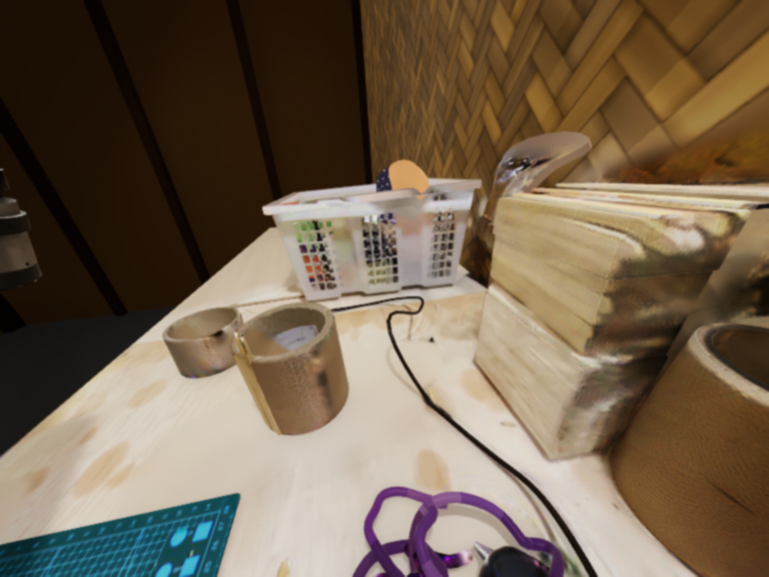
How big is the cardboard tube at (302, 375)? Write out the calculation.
Real size ≈ 13.0 cm
Edges: (270, 308), (326, 424)
Size in pixels = √((326 - 270)² + (424 - 308)²) = 129 px
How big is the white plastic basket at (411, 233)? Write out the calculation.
Real size ≈ 33.3 cm
Edges: (281, 238), (468, 217)
Size in pixels = √((468 - 281)² + (238 - 217)²) = 188 px
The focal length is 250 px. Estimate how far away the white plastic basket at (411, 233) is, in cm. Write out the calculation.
Distance = focal length · real size / size in pixels = 250 · 33.3 / 188 = 44.3 cm
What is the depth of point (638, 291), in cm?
14.3
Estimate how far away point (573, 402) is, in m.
0.175
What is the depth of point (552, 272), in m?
0.177
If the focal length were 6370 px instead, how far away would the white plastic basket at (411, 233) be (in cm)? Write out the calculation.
Distance = focal length · real size / size in pixels = 6370 · 33.3 / 188 = 1128.3 cm
